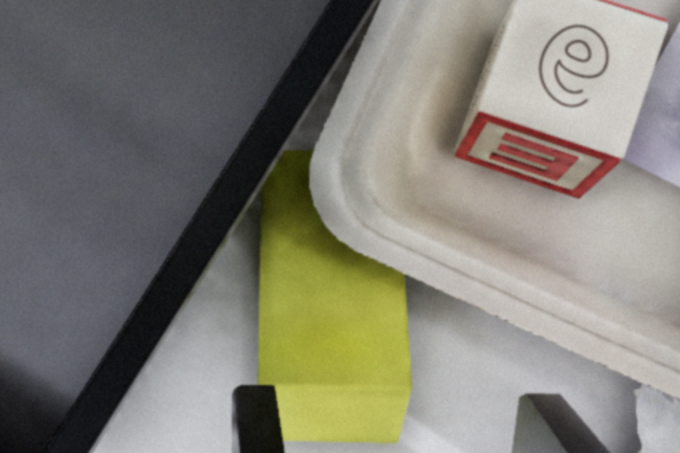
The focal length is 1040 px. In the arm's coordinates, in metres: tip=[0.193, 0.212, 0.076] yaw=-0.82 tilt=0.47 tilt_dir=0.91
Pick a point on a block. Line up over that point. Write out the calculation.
Block: pixel (595, 59)
Going straight down, the gripper lands at: (364, 445)
Gap right in the picture ≈ 0.042 m
Gap up in the picture ≈ 0.074 m
Picture right, in the arm's axes = (cos(yaw), sin(yaw)) = (cos(-0.82), sin(-0.82)) = (0.682, -0.731)
Picture up, in the arm's axes = (-sin(yaw), cos(yaw)) = (0.731, 0.682)
Move = gap right × picture right + gap up × picture up = 0.042 × (0.682, -0.731) + 0.074 × (0.731, 0.682) = (0.083, 0.020) m
New position = tip + move = (0.193, 0.212) + (0.083, 0.020) = (0.276, 0.232) m
Distance to move = √(0.083² + 0.020²) = 0.085 m
Lined up before the move (within 0.02 m)? 0.085 ≥ 0.02, so no
